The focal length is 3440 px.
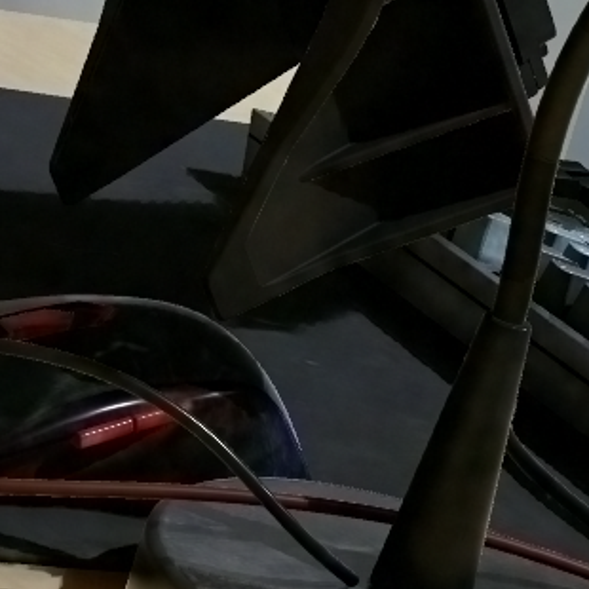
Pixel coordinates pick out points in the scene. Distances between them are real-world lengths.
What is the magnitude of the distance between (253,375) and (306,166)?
0.067m

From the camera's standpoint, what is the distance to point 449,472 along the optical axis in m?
0.711

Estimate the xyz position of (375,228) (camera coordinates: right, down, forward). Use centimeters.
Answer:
(1.8, -1.5, 76.6)

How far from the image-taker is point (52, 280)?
0.951m

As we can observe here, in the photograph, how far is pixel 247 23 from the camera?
32.76 inches

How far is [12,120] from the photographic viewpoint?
111.5 cm

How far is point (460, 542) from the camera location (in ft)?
2.343

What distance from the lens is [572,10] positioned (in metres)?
1.862

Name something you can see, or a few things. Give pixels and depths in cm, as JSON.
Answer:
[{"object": "mouse cable", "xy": [97, 487], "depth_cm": 71.0}]

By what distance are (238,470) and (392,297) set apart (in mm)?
344

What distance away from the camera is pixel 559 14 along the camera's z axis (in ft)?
6.098

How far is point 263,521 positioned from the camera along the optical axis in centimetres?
74.1

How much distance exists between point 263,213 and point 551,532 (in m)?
0.147

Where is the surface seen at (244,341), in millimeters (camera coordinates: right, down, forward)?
(-14, 13, 945)
